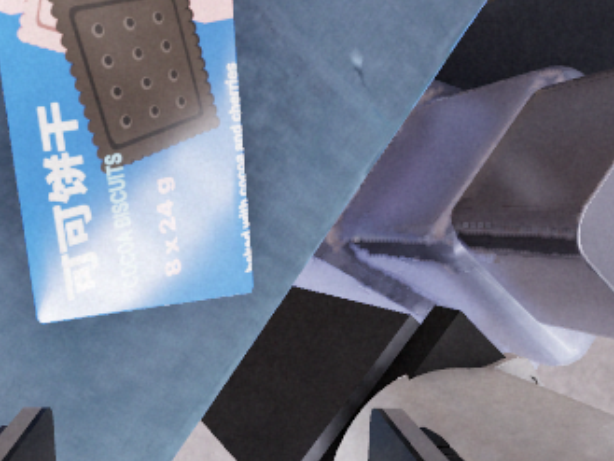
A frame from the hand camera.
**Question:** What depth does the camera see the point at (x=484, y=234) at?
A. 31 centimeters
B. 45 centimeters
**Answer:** B

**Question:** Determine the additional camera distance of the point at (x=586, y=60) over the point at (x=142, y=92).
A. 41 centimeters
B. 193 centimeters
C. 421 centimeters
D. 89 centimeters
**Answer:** A

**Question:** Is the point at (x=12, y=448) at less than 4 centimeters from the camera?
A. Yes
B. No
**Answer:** B

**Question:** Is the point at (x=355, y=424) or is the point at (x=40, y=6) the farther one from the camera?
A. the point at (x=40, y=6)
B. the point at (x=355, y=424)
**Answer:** B

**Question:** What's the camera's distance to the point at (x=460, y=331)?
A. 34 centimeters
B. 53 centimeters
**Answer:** A

